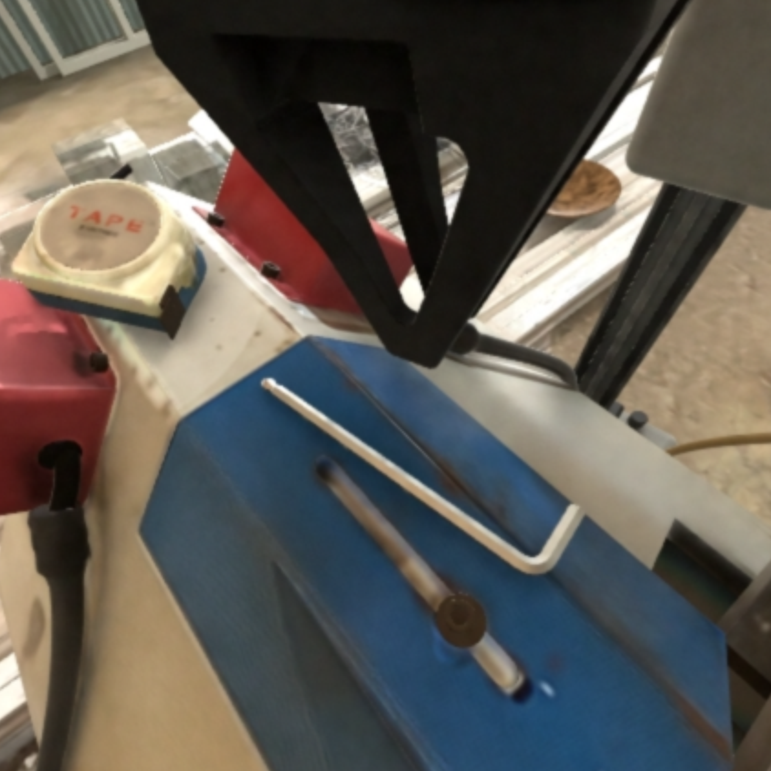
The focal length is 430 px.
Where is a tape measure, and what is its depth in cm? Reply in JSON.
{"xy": [114, 223], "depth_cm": 18.3}
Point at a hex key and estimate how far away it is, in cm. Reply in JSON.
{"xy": [514, 559], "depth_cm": 12.7}
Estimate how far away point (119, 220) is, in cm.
18.4
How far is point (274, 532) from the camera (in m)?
0.141
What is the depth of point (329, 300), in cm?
24.1
